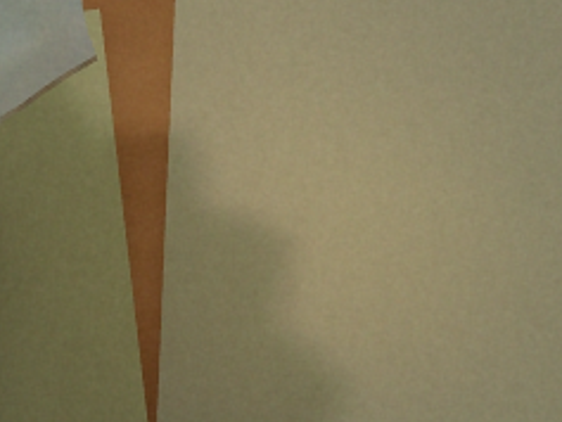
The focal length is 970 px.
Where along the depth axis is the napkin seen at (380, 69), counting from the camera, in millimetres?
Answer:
428
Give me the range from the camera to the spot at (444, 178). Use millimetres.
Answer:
397
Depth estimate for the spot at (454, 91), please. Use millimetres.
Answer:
420
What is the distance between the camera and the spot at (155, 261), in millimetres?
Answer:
383
